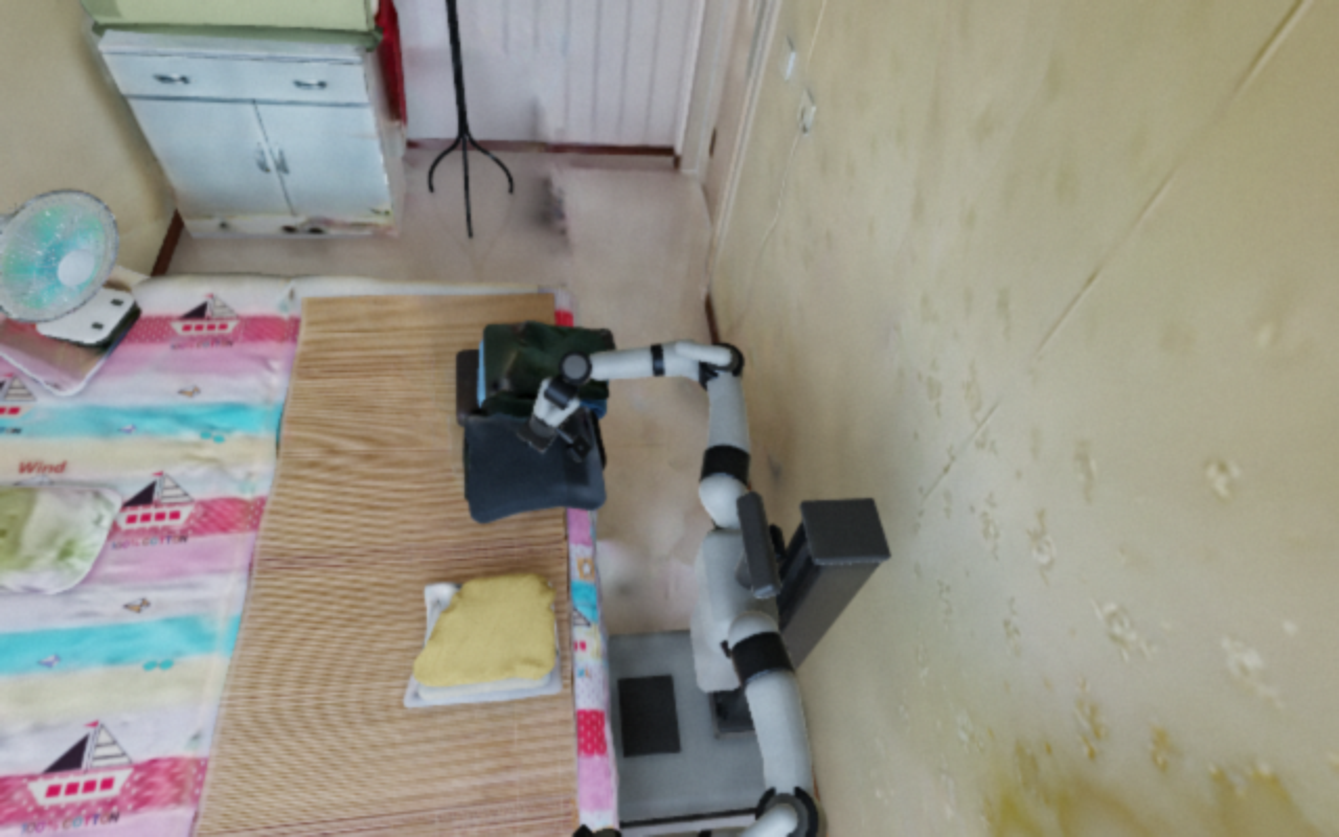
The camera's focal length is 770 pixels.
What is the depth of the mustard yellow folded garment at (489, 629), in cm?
164.2
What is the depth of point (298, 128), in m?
2.750
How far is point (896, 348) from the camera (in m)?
1.555
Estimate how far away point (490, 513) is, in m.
1.628
